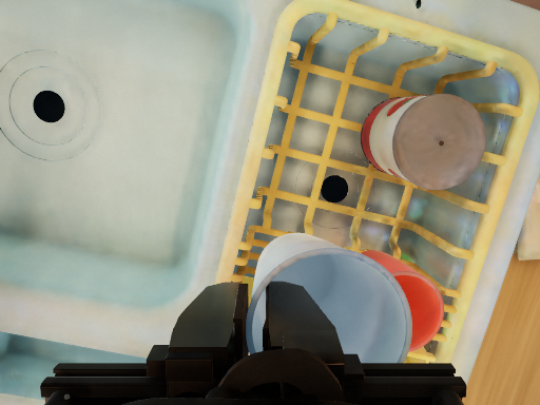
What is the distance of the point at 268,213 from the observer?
11.25 inches

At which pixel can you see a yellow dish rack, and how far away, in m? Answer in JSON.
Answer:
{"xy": [410, 31], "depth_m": 0.224}

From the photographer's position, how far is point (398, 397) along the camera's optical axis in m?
0.114

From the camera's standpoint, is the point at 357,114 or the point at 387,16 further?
the point at 357,114

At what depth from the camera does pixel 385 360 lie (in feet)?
0.513

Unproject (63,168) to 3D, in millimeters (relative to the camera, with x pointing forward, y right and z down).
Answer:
(284, -122, -20)

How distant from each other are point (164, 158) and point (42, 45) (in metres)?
0.091

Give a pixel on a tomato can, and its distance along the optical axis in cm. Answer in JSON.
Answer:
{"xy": [434, 134], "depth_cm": 22.6}

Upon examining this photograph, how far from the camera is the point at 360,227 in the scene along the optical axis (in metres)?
0.302

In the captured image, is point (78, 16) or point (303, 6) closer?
point (303, 6)

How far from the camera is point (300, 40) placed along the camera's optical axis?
27.5cm

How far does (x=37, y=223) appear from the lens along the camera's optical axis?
11.36 inches

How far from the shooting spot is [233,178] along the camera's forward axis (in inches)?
9.27

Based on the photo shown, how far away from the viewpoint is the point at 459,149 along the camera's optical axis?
22.8cm

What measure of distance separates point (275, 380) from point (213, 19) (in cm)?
22.6

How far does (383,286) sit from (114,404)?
8.9 centimetres

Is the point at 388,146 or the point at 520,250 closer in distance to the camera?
the point at 388,146

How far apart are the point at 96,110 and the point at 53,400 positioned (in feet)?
0.670

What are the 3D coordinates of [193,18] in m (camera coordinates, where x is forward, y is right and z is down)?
(0.274, -0.044, -0.105)
